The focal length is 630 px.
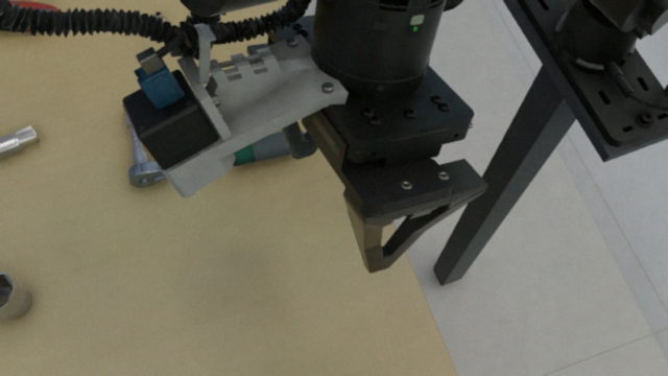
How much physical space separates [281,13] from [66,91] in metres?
0.364

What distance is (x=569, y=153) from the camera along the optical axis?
1402 mm

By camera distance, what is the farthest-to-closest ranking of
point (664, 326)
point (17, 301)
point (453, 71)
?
point (453, 71) → point (664, 326) → point (17, 301)

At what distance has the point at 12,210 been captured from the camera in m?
0.538

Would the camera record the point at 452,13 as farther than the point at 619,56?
Yes

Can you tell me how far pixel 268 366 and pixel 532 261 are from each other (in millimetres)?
930

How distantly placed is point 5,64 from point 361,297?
40.0 cm

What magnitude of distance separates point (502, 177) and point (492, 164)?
0.026 m

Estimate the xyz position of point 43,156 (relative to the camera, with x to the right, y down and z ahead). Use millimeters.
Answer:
(-257, -28, 559)

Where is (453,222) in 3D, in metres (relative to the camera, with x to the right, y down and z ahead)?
(0.251, 0.074, 1.330)

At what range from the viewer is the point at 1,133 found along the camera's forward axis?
568 mm

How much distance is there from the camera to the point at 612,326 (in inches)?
49.09

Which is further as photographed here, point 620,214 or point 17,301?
point 620,214

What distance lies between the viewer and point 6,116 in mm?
575

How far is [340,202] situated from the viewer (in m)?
0.545

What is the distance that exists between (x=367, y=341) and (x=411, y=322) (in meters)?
0.038

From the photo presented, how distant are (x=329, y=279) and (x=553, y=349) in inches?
34.00

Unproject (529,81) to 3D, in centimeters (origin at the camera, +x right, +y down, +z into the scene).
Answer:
(45.7, -24.7, 147.5)

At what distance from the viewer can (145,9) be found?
0.625 metres

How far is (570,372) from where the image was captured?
121.0 centimetres

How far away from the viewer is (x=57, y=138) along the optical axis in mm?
567

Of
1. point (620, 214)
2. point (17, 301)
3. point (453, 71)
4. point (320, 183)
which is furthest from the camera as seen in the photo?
point (453, 71)

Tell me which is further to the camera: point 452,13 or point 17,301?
point 452,13
